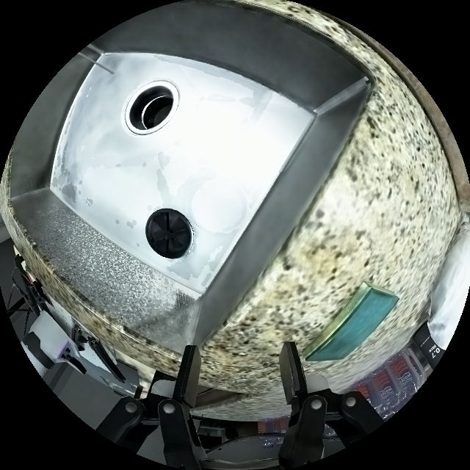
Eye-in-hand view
Give the end-effector-frame move to the black sink stopper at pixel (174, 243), all three parts. Round it.
left: 11 cm, up: 0 cm, forward: 20 cm
Give the end-effector-frame move to the spot at pixel (158, 111), all three parts. Round it.
left: 18 cm, up: 29 cm, forward: 28 cm
Give the end-effector-frame move to the spot at pixel (305, 363), all three parts. Round it.
right: 10 cm, down: 13 cm, forward: 5 cm
Give the end-effector-frame move to the spot at pixel (327, 196), all three parts. Round it.
right: 6 cm, up: 9 cm, forward: 4 cm
How far is it from the fingertips to the green sponge? Round it.
11 cm
